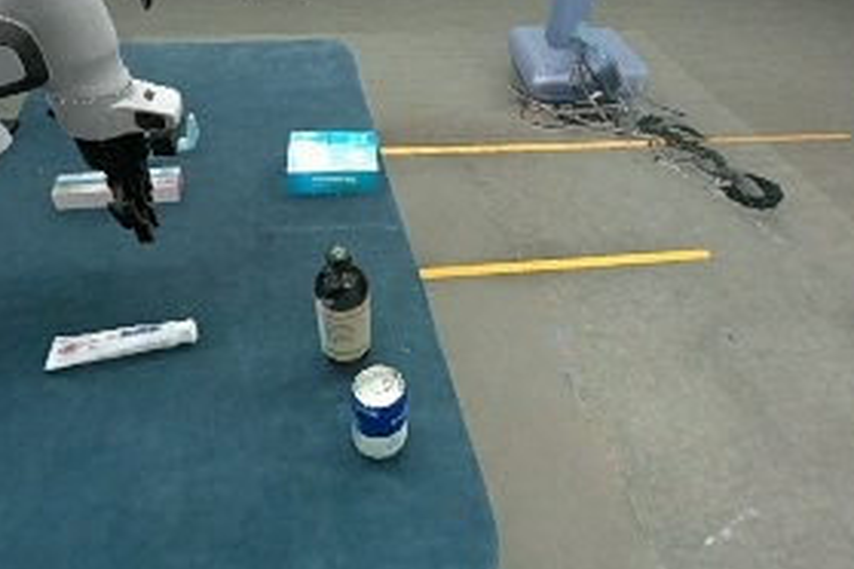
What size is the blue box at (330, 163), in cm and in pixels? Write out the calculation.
Physical span ≈ 16.1 cm
Opposite edges: (287, 163), (376, 163)
Apparent span = 376 - 287 = 89 px
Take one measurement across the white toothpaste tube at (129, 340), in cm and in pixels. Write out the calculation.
Physical span ≈ 16.2 cm
Opposite edges: (49, 353), (174, 333)
Apparent span = sqrt((174 - 49)^2 + (353 - 333)^2) = 127 px
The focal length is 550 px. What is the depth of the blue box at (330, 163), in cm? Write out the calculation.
Distance from the camera = focal length * physical span / apparent span = 550 * 16.1 / 89 = 99.5 cm
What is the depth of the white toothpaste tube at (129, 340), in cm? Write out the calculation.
Distance from the camera = focal length * physical span / apparent span = 550 * 16.2 / 127 = 70.2 cm
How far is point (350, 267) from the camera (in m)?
0.653
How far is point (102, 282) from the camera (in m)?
0.838
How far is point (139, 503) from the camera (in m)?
0.619
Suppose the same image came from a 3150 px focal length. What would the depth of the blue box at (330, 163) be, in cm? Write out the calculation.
Distance from the camera = focal length * physical span / apparent span = 3150 * 16.1 / 89 = 569.8 cm
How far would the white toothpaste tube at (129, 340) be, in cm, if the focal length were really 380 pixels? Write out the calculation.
Distance from the camera = focal length * physical span / apparent span = 380 * 16.2 / 127 = 48.5 cm
